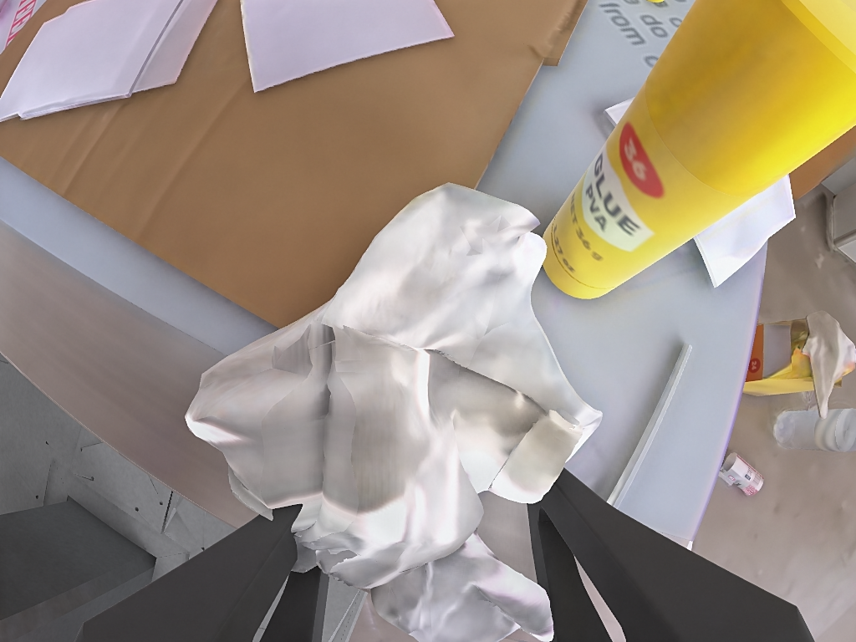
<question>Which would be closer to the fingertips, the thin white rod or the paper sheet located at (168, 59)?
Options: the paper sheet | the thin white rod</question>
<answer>the thin white rod</answer>
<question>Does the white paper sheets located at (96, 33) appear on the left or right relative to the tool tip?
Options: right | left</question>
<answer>left</answer>
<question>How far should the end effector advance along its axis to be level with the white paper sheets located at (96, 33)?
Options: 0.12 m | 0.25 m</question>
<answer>0.12 m</answer>
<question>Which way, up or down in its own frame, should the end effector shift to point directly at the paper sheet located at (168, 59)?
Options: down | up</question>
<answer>up</answer>
